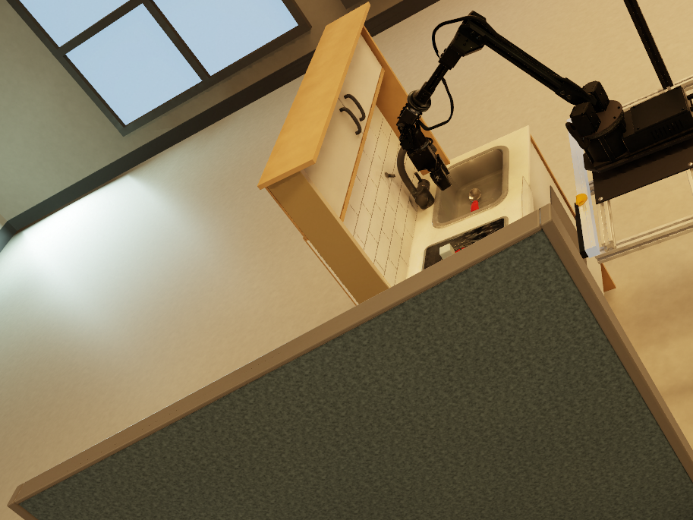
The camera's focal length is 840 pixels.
What is the distance between the camera and the surface at (492, 343) in m? Use a full sentence.
=> From where the picture was taken, the surface at (492, 343) is about 1.31 m away.
How far into the scene is the surface at (139, 457), counting from the camera in m? Use a full sentence.
=> In camera coordinates, the surface at (139, 457) has a depth of 1.42 m.
How far does the camera sit from the surface at (604, 445) in m? Tell me briefly.
=> The depth of the surface at (604, 445) is 1.43 m.
Which object, the surface at (499, 246) or the surface at (164, 377), has more distance to the camera? Use a full sentence.
=> In this photo, of the surface at (499, 246) and the surface at (164, 377), the more distant one is the surface at (164, 377).
Find the depth of the surface at (310, 461). In m, please. Use a full sentence.
=> The camera sees the surface at (310, 461) at a depth of 1.44 m.
